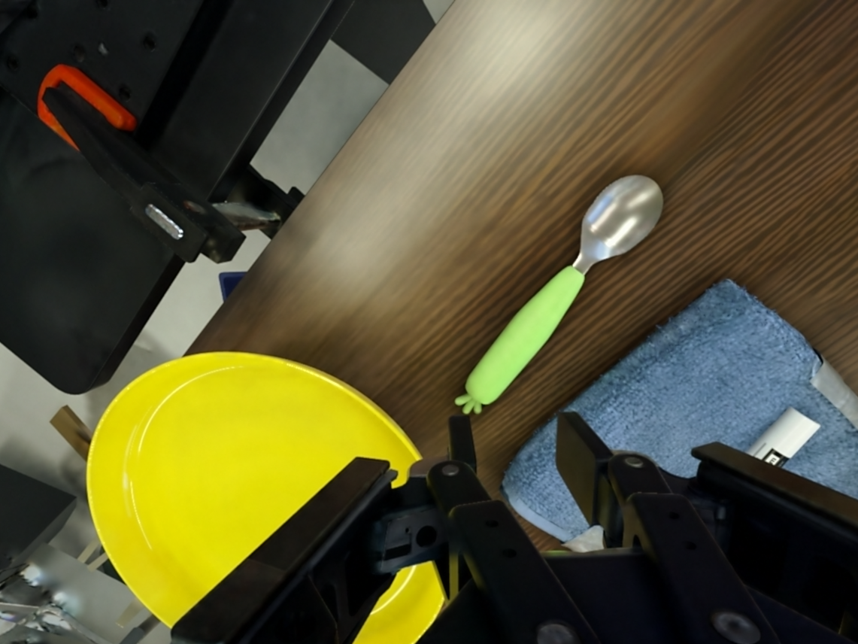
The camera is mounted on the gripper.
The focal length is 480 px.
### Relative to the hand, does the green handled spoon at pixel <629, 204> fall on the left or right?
Right.

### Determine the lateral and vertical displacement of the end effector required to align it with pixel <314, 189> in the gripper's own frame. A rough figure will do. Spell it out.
Nine centimetres to the left, nine centimetres up.

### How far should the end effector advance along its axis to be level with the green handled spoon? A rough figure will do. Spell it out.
Nine centimetres.

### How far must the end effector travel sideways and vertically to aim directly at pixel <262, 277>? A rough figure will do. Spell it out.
Thirteen centimetres to the left, four centimetres up.

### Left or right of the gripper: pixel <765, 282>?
Right.

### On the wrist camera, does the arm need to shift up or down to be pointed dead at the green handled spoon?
Up.

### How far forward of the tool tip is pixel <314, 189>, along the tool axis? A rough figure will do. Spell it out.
Thirteen centimetres.

